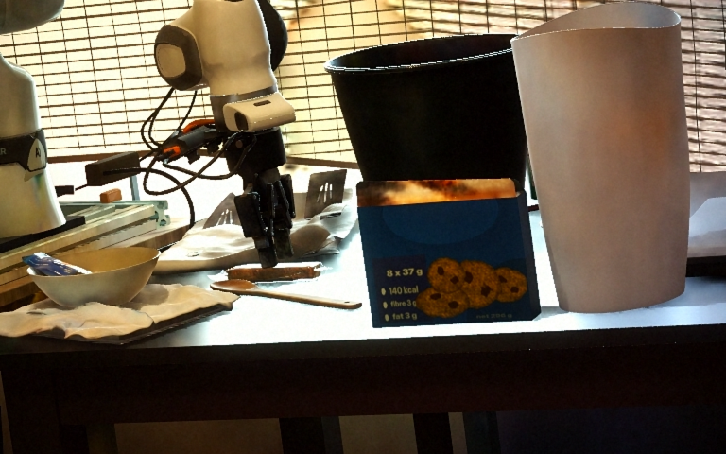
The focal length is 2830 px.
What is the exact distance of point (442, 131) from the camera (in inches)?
137.36

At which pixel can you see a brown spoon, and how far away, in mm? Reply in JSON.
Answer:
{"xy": [241, 288], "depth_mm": 3603}

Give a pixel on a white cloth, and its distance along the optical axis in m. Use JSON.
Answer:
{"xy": [161, 317], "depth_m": 3.404}

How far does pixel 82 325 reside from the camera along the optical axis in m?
3.389

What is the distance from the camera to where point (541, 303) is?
3.305m

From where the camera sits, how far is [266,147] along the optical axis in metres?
3.582

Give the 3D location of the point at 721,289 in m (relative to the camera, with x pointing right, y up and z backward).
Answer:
(0.412, -0.072, -3.250)

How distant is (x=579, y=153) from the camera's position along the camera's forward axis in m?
3.145

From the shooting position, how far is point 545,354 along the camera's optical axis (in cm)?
324.1

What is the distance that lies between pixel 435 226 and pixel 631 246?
226mm

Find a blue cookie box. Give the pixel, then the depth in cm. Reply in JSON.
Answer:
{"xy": [455, 261], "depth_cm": 322.9}

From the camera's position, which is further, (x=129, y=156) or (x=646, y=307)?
(x=129, y=156)

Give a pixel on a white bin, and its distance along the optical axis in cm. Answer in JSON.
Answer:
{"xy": [623, 260], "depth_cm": 318.4}

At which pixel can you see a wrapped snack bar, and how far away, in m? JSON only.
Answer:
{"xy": [312, 268], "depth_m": 3.603}

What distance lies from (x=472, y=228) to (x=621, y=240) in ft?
0.562

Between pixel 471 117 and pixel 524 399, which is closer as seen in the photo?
pixel 524 399

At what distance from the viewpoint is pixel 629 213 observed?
3164mm

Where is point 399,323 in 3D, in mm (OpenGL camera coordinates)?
(42, -111, -3269)

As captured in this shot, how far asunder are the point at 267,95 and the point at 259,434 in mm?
1547

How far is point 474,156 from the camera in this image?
350.7cm

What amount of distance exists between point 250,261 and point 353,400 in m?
0.464
